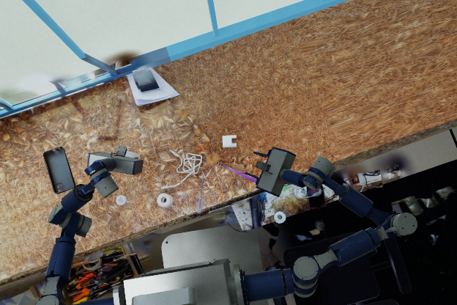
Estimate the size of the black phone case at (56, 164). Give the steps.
Actual span ≈ 16.9 cm
Edges: (52, 149), (65, 191)
Apparent span = √((65 − 52)² + (191 − 149)²) = 44 px
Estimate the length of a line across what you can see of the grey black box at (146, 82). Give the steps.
Actual span ≈ 8.1 cm
Edges: (142, 72), (151, 92)
Apparent span = √((151 − 142)² + (92 − 72)²) = 22 px
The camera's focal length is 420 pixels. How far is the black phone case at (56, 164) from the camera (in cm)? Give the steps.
Distance from the camera = focal length × actual span ÷ apparent span = 420 × 16.9 ÷ 44 = 161.3 cm
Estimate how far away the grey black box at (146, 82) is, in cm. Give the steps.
Distance from the camera = focal length × actual span ÷ apparent span = 420 × 8.1 ÷ 22 = 154.6 cm
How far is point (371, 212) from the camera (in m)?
1.28
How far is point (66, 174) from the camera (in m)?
1.58
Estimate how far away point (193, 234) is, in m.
2.23
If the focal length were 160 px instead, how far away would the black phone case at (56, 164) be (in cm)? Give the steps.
Distance from the camera = focal length × actual span ÷ apparent span = 160 × 16.9 ÷ 44 = 61.5 cm
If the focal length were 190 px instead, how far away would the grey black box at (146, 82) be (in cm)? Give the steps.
Distance from the camera = focal length × actual span ÷ apparent span = 190 × 8.1 ÷ 22 = 70.0 cm
